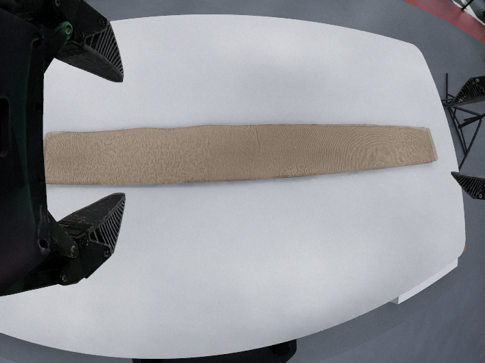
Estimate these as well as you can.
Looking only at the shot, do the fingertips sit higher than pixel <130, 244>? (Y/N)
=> Y.
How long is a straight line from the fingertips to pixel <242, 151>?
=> 7.6 in.
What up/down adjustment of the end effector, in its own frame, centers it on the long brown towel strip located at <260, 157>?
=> 1.3 in down.
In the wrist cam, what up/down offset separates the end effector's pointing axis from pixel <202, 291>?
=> 8.8 in down.
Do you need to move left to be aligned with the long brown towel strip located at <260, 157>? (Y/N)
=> N.
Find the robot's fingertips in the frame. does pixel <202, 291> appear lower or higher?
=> Lower.
